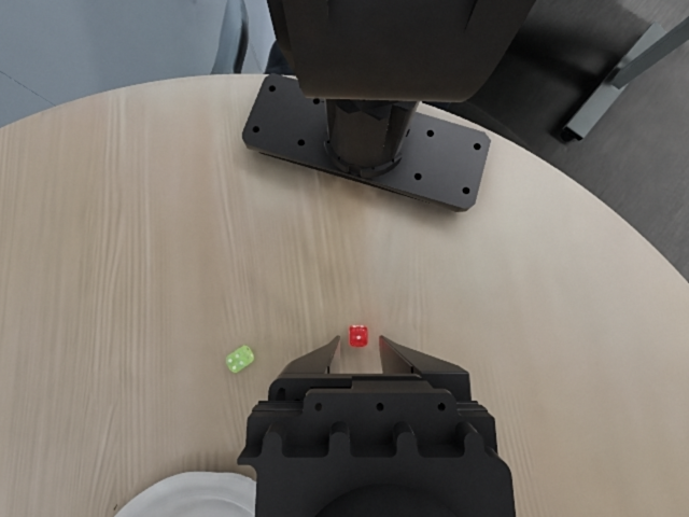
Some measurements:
Prompt: Does the lime green die at (236, 363) sit beyond the 9 centimeters mark from the camera? Write 1 for yes and 0 for no.
Response: 1

Prompt: How far from the camera would you say the spot at pixel (402, 242) is? Give it in centimeters.
Response: 18.8

Prompt: Tell me the distance between the camera and the spot at pixel (57, 441). Give it in centimeters.
Response: 16.8

Prompt: Where along the depth axis is the spot at pixel (310, 284), counting from the camera? Give it in centimeters.
Response: 18.4

Prompt: Please tell me the depth of the spot at pixel (574, 302) as seen from the camera. Give it in centimeters.
Response: 18.2

Prompt: Now find how far the spot at pixel (477, 288) is from the lime green die at (236, 363). Give it in centimeters.
Response: 19.9

